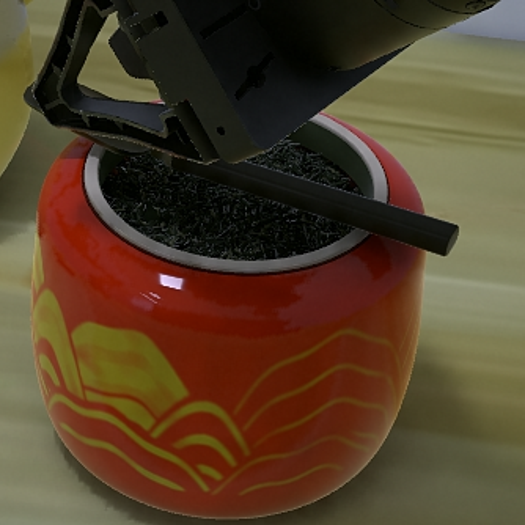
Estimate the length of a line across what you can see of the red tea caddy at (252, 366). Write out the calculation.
True size ≈ 12.2 cm
Opposite edges: (31, 293), (397, 414)
Apparent size = √((397 − 31)² + (414 − 293)²) = 385 px
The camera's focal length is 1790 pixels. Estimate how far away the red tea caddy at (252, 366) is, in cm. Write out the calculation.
Depth = focal length × true size ÷ apparent size = 1790 × 12.2 ÷ 385 = 56.7 cm
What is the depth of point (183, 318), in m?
0.52
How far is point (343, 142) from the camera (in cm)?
58.0
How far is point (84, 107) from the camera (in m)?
0.50
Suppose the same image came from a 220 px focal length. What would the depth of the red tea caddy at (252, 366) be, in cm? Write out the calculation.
Depth = focal length × true size ÷ apparent size = 220 × 12.2 ÷ 385 = 7.0 cm
